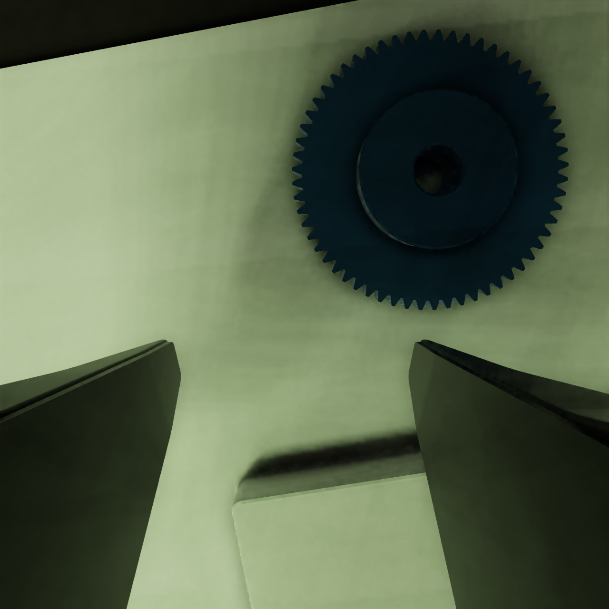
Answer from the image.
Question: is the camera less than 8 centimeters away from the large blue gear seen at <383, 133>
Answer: No

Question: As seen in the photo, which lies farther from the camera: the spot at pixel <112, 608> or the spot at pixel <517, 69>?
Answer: The spot at pixel <517, 69>

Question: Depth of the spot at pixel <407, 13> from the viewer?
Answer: 13.9 centimeters

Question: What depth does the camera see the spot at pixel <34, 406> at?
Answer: 6.2 centimeters

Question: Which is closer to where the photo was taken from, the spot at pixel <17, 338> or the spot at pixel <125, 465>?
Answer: The spot at pixel <125, 465>

